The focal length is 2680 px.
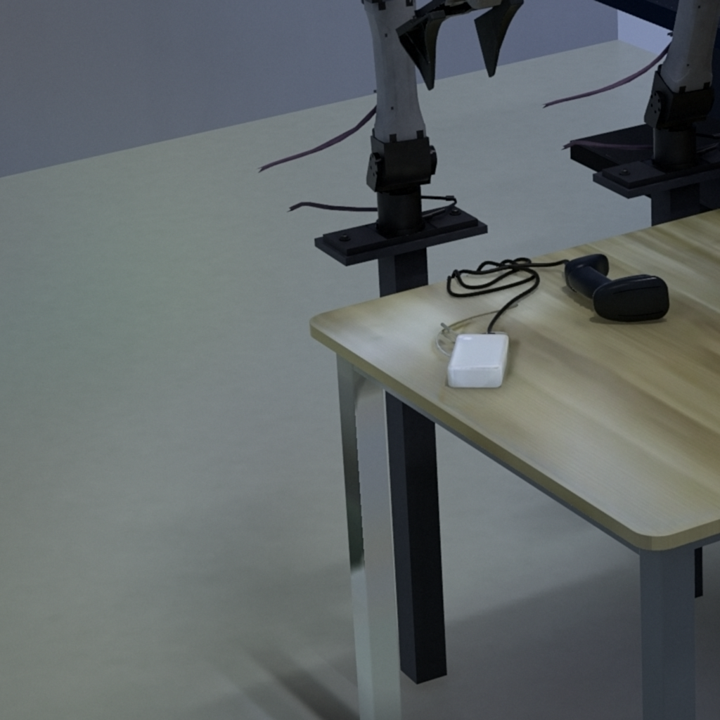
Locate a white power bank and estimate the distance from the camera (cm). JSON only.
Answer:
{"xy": [463, 368], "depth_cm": 327.0}

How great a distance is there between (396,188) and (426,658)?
0.746 meters

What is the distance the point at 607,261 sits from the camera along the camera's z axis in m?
3.559

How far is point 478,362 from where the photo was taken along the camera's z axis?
10.773ft

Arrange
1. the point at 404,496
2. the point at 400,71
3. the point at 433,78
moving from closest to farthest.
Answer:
1. the point at 433,78
2. the point at 400,71
3. the point at 404,496

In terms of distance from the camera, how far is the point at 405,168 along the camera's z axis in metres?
3.672

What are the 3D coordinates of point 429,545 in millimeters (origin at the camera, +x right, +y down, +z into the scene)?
(103, 274, 3941)

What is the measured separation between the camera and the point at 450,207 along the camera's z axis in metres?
3.800

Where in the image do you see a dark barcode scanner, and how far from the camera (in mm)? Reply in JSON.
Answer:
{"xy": [631, 296], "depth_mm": 3416}

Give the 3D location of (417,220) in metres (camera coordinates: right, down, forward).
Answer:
(0.080, -0.195, 3.734)

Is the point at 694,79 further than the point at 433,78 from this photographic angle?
Yes

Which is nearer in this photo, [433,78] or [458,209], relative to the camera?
[433,78]

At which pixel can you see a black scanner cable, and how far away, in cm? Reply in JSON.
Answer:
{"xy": [503, 266], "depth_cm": 361.6}

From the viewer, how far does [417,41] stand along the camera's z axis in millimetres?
3373

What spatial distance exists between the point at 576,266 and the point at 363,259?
33.1cm

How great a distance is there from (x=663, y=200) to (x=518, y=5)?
2.226ft

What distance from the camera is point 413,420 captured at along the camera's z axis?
3.853 m

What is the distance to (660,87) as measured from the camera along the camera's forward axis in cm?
386.8

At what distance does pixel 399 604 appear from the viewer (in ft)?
13.134

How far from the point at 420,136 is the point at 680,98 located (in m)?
0.419
